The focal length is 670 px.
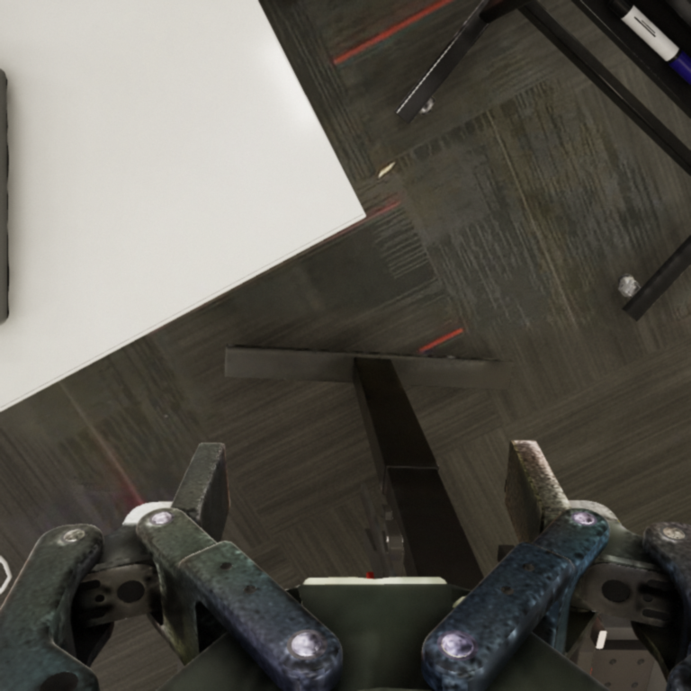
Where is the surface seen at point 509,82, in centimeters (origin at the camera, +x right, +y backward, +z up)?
(32.8, -133.5, 52.6)

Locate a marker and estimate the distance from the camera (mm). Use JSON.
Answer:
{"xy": [623, 7], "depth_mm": 765}

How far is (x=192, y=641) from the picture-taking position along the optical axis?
0.461ft

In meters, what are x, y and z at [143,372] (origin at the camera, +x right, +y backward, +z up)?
(-0.441, -1.461, -0.058)

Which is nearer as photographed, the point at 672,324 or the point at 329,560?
the point at 672,324

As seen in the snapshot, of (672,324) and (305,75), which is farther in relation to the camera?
(672,324)

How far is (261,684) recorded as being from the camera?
11.4 cm

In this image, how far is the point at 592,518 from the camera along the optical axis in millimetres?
155

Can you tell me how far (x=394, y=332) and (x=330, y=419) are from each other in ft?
0.820

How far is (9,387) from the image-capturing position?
34.9 centimetres

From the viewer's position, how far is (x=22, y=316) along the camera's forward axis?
0.338 m

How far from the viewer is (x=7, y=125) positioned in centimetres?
31.0

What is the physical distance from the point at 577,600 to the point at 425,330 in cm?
133.3

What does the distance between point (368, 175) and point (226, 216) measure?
1.083 meters

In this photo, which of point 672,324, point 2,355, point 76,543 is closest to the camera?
point 76,543

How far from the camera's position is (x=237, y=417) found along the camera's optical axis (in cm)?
151.0

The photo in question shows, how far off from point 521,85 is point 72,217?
1214 mm

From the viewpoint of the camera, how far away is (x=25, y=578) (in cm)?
13.6
